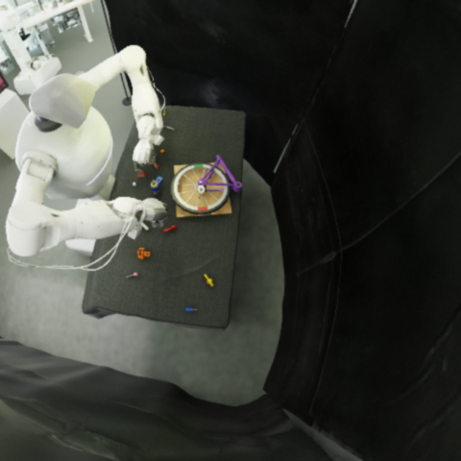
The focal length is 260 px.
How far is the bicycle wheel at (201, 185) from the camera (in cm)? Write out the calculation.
Real size ≈ 32.1 cm
Edge pixels: (170, 188), (240, 183)
Size in the image = √((240 - 170)² + (188 - 183)²) = 70 px
Depth = focal length × real size / size in the image = 260 × 32.1 / 70 = 119.2 cm
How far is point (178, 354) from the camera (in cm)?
162.7
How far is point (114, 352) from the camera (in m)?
1.626
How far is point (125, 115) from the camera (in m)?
2.408
